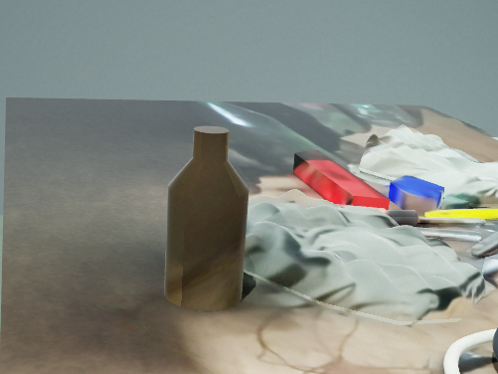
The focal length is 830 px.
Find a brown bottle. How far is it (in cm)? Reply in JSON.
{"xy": [205, 216], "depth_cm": 54.5}
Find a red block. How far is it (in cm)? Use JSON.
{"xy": [359, 192], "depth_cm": 79.0}
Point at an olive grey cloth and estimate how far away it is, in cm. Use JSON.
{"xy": [299, 249], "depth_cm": 63.8}
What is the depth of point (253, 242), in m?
0.633
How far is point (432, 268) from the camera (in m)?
0.609
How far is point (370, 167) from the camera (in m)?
0.946
